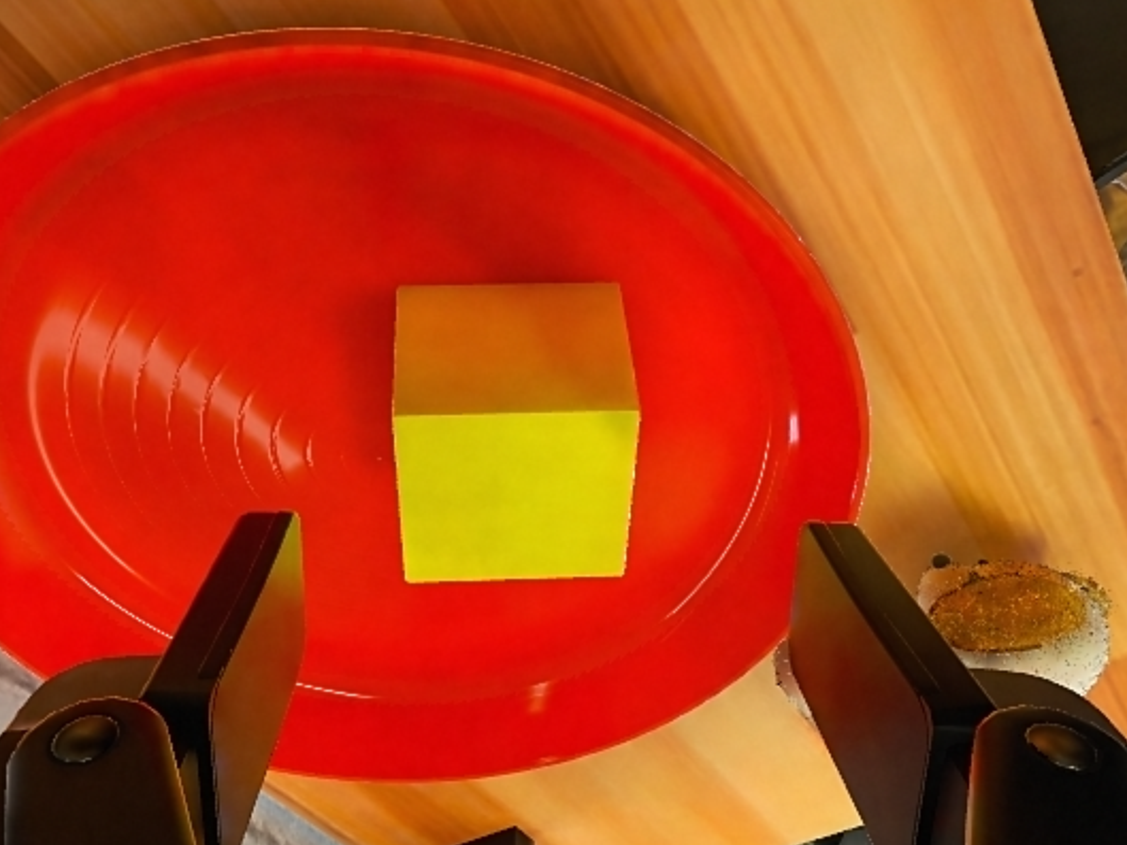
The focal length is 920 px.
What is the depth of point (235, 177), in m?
0.155
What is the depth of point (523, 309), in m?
0.162
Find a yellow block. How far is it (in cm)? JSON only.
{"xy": [550, 494], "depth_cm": 15.8}
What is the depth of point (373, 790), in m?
0.264
